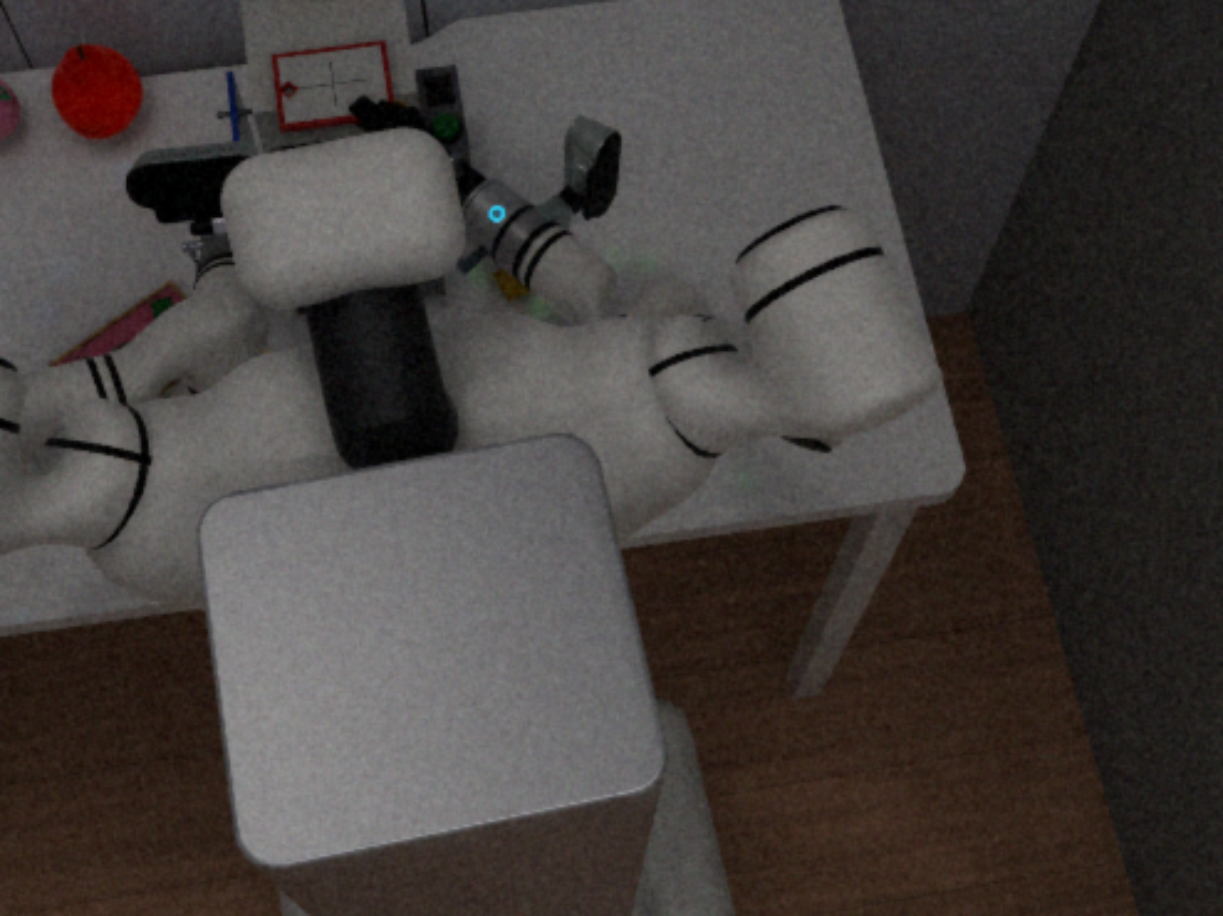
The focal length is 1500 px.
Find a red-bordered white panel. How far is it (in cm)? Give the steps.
Location: (350, 65)
Endpoints: (275, 94), (391, 78)
Size in the image = sqrt((391 - 275)**2 + (94 - 78)**2) = 117 px
Actual size ~ 10.0 cm
Distance = focal length * actual size / size in the image = 1500 * 10.0 / 117 = 128.2 cm
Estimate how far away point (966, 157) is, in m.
1.914
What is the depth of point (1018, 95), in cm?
181.1
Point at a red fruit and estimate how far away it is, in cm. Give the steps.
Location: (80, 80)
Endpoints: (97, 44), (97, 138)
Size in the image = 138 - 44 = 94 px
Actual size ~ 8.6 cm
Distance = focal length * actual size / size in the image = 1500 * 8.6 / 94 = 137.2 cm
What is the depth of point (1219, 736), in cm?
166.7
